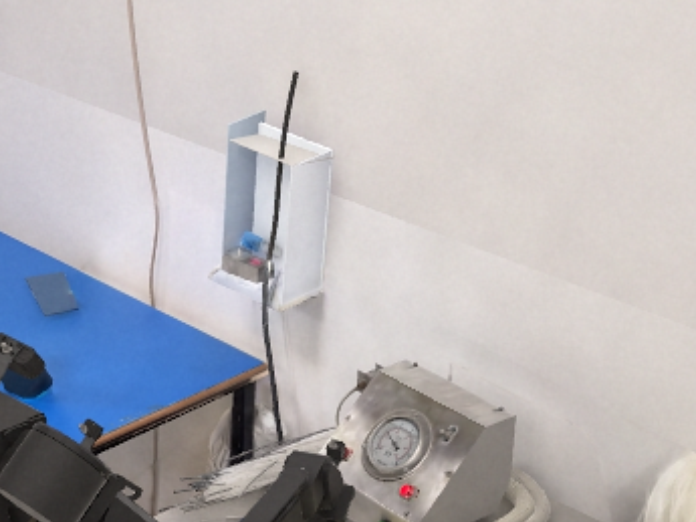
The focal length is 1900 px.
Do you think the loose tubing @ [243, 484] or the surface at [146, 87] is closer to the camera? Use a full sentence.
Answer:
Of the loose tubing @ [243, 484] and the surface at [146, 87], the one in front from the camera's view is the loose tubing @ [243, 484].
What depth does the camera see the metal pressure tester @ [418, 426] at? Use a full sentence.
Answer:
In this image, the depth of the metal pressure tester @ [418, 426] is roughly 315 centimetres.
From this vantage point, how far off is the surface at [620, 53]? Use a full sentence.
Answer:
Measured from the camera, the surface at [620, 53] is 291 centimetres away.
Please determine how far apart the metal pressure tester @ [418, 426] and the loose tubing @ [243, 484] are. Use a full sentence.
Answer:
The straight-line distance between the metal pressure tester @ [418, 426] and the loose tubing @ [243, 484] is 35 centimetres.
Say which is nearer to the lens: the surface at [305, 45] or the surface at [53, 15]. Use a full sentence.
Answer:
Of the surface at [305, 45] and the surface at [53, 15], the camera is closer to the surface at [305, 45].
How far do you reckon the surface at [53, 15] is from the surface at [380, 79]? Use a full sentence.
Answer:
Taking depth into account, the surface at [53, 15] and the surface at [380, 79] are 102 centimetres apart.
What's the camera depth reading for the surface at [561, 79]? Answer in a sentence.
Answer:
The camera's distance to the surface at [561, 79] comes out to 301 centimetres.
